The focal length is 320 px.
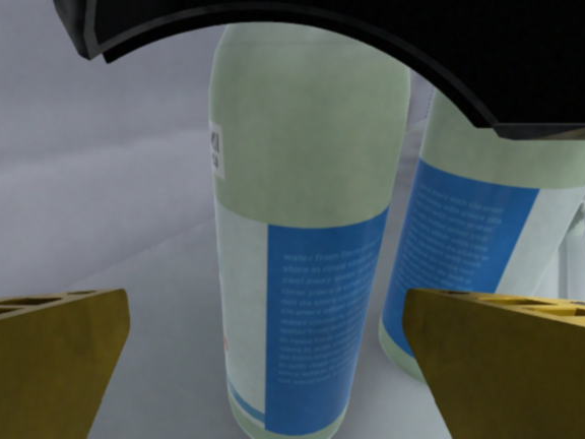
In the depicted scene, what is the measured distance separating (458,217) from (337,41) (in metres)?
0.093

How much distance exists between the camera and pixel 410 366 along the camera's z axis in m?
0.174

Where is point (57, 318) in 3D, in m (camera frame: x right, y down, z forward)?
(-0.047, 0.020, 0.059)

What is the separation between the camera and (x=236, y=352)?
4.78 inches

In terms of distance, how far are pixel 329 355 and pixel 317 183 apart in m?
0.065

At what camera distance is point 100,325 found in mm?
75

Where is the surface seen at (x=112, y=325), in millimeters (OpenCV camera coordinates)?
(-49, 29, 81)

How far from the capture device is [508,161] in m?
0.119

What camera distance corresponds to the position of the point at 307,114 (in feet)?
0.240

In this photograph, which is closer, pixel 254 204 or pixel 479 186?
pixel 254 204

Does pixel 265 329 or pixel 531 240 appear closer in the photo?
pixel 265 329

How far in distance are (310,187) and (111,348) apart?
0.068 meters

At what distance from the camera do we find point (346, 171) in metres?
0.081

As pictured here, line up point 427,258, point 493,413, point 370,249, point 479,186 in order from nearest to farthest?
point 493,413, point 370,249, point 479,186, point 427,258

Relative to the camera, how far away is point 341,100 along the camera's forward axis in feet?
0.239

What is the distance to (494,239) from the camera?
5.17 inches

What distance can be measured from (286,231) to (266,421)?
9.0 centimetres
